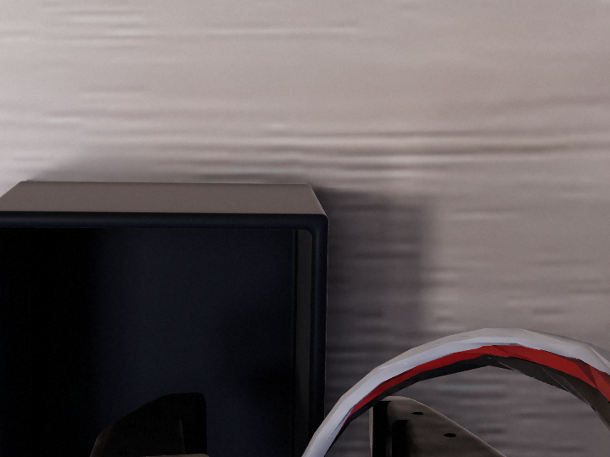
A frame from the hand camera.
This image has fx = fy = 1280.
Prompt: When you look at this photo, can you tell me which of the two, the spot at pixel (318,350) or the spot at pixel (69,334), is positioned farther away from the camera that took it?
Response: spot at pixel (69,334)

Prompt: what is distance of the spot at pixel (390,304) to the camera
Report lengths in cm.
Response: 22.5

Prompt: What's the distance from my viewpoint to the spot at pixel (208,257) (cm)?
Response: 22.0

